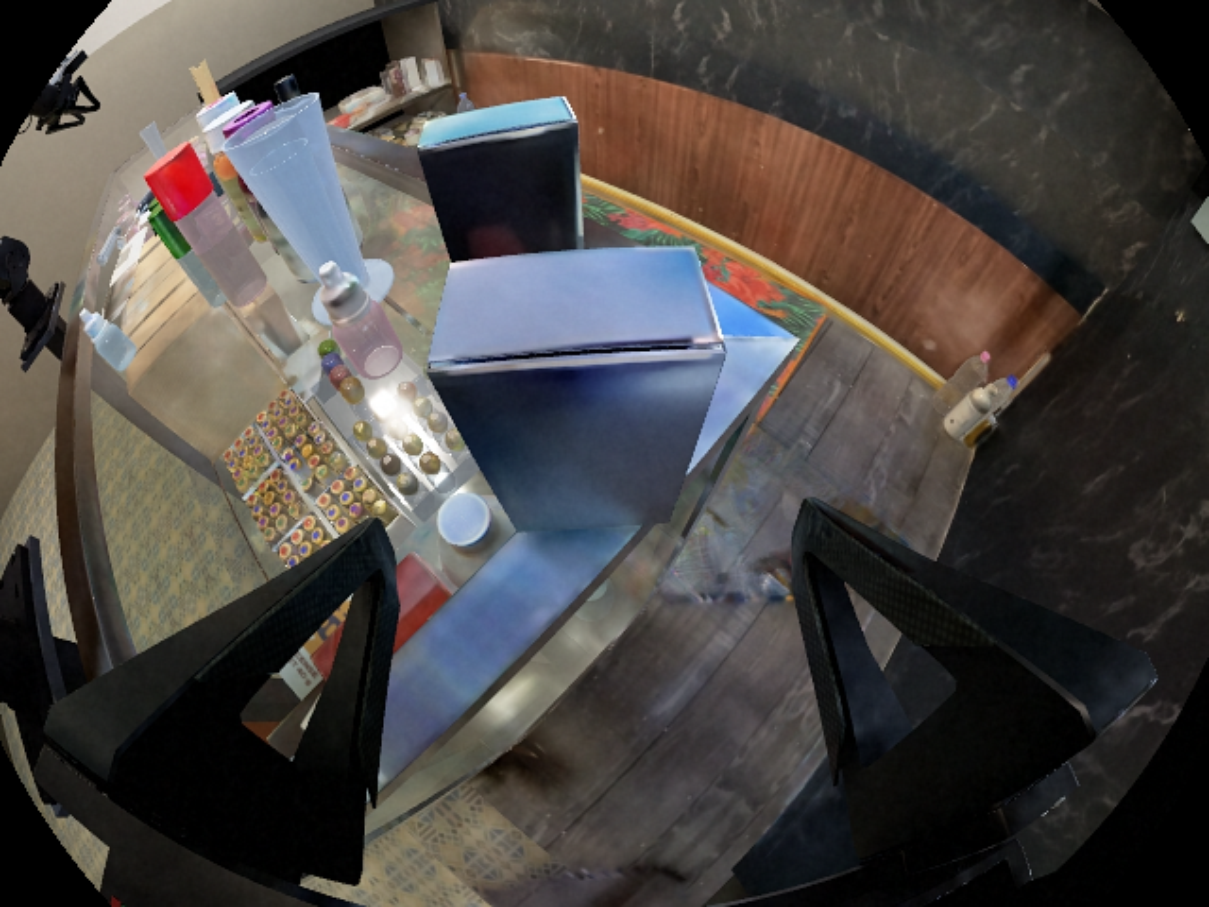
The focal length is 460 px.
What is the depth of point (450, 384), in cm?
8.8
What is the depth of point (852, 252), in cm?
127.4
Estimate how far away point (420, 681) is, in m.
0.147
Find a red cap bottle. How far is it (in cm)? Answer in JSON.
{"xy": [231, 256], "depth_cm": 21.1}
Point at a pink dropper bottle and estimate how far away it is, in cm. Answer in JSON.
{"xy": [373, 339], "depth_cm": 18.7}
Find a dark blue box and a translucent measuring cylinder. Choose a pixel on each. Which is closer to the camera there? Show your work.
Dark blue box: at (558, 416), depth ~ 10.2 cm
Translucent measuring cylinder: at (297, 182), depth ~ 15.3 cm
Depths: 10.2 < 15.3
Closer: dark blue box
